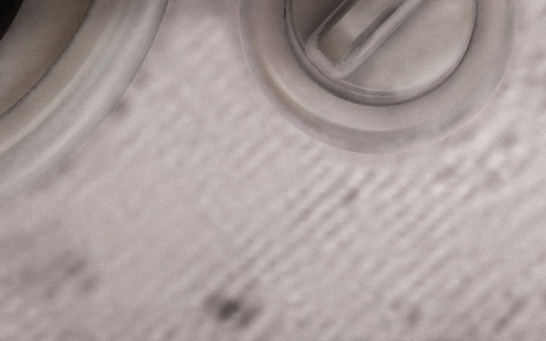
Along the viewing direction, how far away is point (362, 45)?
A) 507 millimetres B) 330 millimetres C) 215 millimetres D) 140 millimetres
C
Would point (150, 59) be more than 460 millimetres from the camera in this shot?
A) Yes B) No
B
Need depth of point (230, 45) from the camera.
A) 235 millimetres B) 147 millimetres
A
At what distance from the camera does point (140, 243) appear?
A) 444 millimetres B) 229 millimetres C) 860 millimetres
B
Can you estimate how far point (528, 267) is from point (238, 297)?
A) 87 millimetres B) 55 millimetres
B
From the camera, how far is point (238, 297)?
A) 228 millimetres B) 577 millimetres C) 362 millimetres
A
